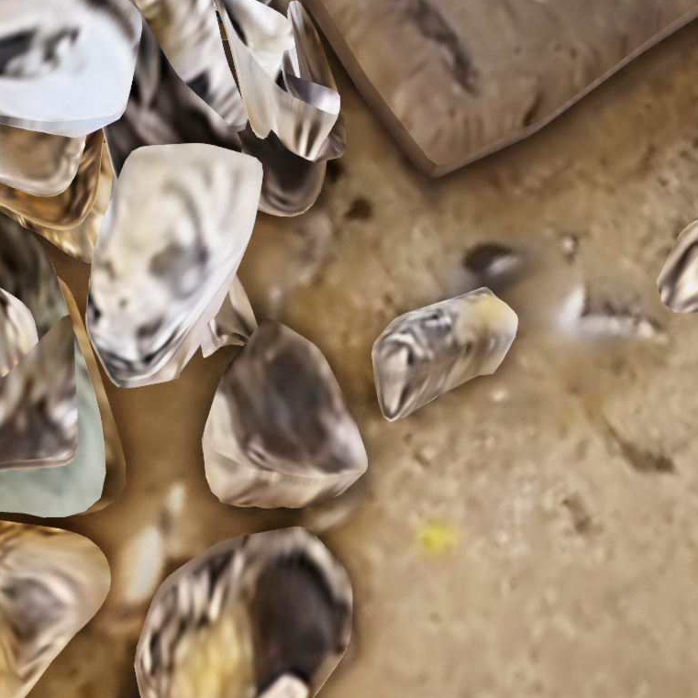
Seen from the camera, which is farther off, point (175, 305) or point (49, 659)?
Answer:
point (49, 659)
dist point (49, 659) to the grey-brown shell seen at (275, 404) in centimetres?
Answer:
7.9
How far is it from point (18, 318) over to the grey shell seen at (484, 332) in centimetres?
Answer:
11.1
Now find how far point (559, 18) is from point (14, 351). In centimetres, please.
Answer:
16.5
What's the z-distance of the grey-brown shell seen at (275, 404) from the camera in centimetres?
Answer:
23.0
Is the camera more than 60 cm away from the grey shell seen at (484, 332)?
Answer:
No
